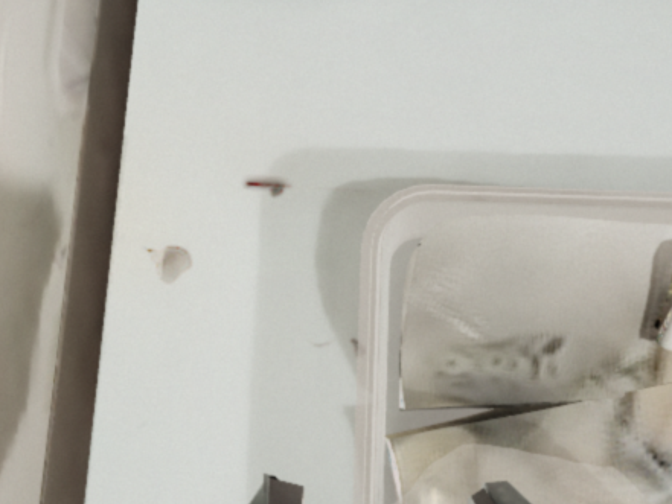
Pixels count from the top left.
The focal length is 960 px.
Where along the depth axis is the spot at pixel column 534, row 302, counting from the camera (millimetres)? Leave out the unit. 196
Depth of the spot at pixel column 634, row 320 from the viewer (millimetres)? Leave out the unit. 199
Depth to the spot at pixel column 604, row 379, please. Report lengths in millimetres. Leave out the unit. 200
Is the spot at pixel column 668, row 274 less than 300mm from the camera? yes
At what distance from the camera does the spot at pixel column 662, row 347 appear (millimetres)? Leave out the unit. 200
What distance separates the spot at pixel column 550, row 437 from the camera (millimetres)? Leave out the unit. 201
Could you estimate how far the spot at pixel column 509, row 303 is from the camera (millimetres)? Leave out the unit. 196
